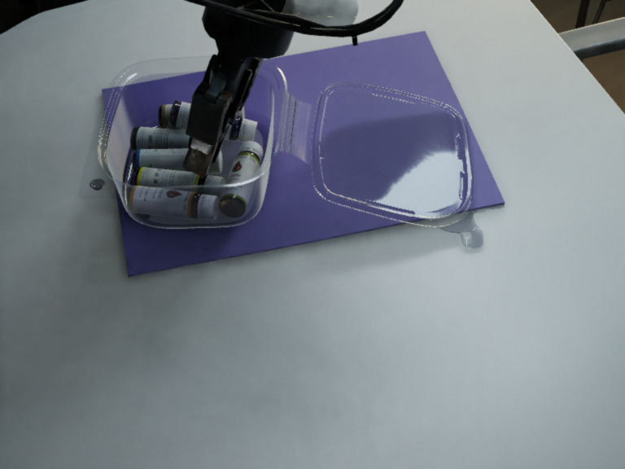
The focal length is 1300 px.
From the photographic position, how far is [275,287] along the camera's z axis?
1066 millimetres

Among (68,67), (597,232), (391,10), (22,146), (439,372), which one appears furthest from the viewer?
(68,67)

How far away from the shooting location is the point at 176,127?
47.18 inches

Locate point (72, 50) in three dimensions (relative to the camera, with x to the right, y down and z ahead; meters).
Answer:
(-0.244, -0.186, 1.318)

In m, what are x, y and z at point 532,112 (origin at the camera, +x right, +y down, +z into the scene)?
(0.203, -0.112, 1.200)

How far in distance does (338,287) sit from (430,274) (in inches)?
2.99

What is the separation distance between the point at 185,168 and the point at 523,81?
0.34 metres

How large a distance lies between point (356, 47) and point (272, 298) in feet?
1.10

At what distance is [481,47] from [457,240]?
268 millimetres

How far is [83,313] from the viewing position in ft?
3.48

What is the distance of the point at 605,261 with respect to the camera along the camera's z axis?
1060 millimetres

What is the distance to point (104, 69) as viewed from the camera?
129.2cm

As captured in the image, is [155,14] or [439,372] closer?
[439,372]

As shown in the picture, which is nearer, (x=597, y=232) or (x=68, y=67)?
(x=597, y=232)

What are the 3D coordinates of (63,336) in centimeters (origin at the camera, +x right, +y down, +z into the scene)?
(-20.0, 8.2, 104.4)

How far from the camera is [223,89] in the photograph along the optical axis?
40.90 inches

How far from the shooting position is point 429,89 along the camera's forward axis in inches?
48.41

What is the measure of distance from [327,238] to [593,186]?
0.774 feet

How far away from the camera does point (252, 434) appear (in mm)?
962

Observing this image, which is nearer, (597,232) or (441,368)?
(441,368)

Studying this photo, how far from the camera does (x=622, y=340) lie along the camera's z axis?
3.282 feet

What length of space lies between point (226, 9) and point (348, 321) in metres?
0.27

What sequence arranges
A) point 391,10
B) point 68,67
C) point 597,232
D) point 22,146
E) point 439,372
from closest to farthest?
point 391,10
point 439,372
point 597,232
point 22,146
point 68,67
